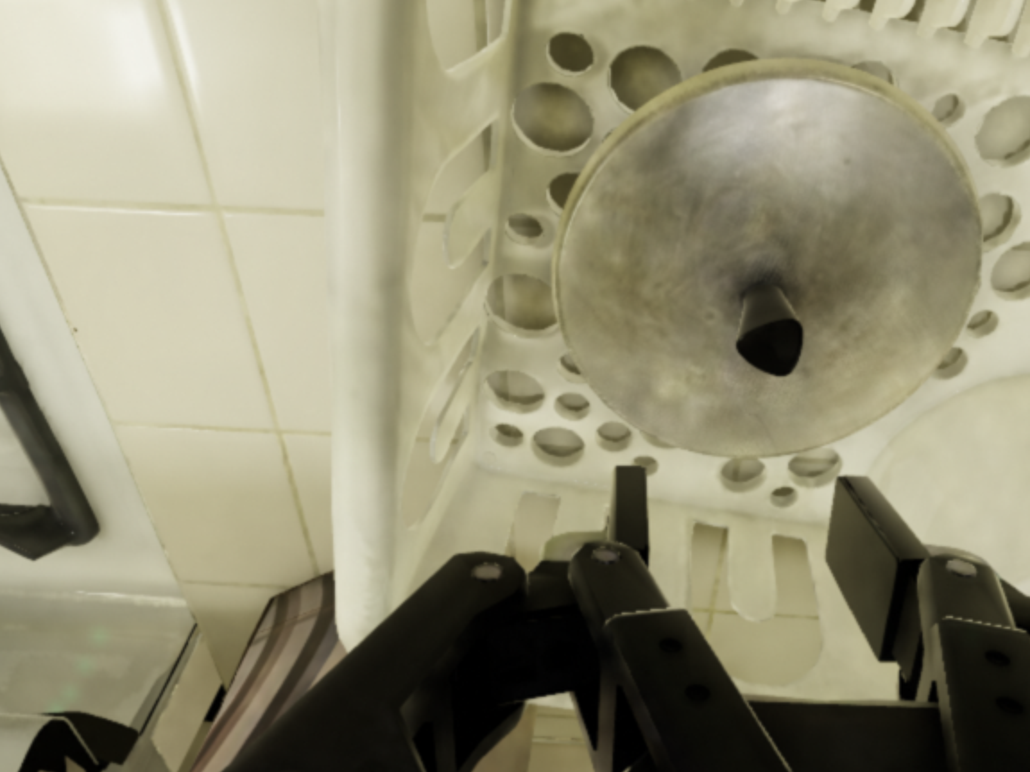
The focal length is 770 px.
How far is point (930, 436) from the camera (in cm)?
32.4
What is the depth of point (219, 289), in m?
0.329
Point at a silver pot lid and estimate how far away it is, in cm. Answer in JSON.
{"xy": [815, 296], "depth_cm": 27.6}
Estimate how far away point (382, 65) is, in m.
0.167
